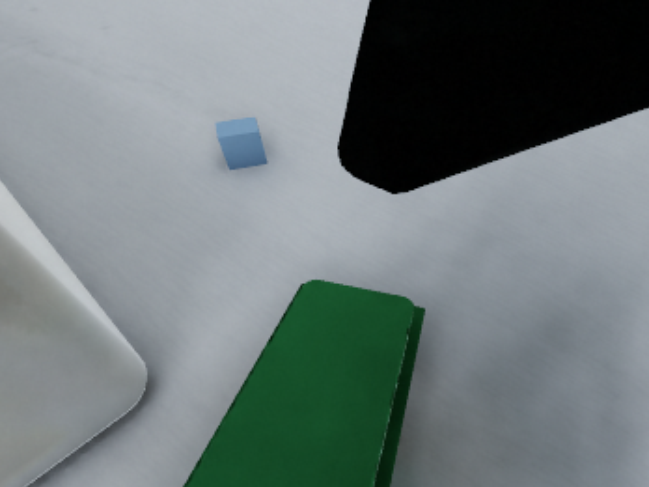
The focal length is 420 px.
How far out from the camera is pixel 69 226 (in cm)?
18.0

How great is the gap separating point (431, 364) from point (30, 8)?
0.300m

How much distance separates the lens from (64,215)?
184 mm

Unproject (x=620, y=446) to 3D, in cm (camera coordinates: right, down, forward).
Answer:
(8.8, 6.0, 10.1)

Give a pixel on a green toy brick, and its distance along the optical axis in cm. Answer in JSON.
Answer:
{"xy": [325, 396], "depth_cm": 7.3}

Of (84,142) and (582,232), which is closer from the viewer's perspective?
(582,232)

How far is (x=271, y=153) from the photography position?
0.198 metres

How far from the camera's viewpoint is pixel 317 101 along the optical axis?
0.723 ft

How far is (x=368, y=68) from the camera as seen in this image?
63mm

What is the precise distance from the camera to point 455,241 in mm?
157

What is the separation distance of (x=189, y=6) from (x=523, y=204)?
8.98 inches

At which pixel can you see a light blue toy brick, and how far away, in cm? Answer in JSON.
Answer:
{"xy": [239, 148], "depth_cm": 18.6}

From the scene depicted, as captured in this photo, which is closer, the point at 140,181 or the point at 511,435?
the point at 511,435

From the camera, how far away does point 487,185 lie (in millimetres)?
175

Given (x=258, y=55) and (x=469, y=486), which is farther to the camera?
(x=258, y=55)

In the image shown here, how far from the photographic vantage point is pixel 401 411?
0.074m

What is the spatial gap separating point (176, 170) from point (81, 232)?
0.043 meters

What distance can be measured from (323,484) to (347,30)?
0.837ft

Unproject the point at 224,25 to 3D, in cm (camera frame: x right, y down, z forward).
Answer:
(-4.9, -11.7, 27.1)
